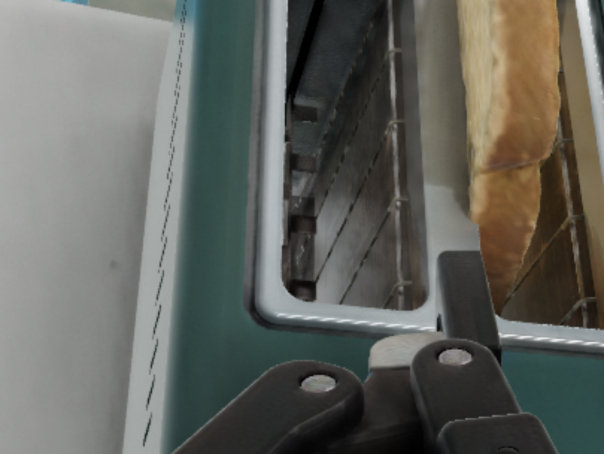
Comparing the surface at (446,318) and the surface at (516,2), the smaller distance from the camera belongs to the surface at (446,318).
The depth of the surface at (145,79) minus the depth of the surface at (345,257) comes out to 106mm.
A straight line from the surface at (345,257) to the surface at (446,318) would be 210mm long.
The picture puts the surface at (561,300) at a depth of 328mm.
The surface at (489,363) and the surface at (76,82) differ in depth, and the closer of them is the surface at (489,363).
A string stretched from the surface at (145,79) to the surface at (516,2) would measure 256mm.
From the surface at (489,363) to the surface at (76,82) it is 357mm.
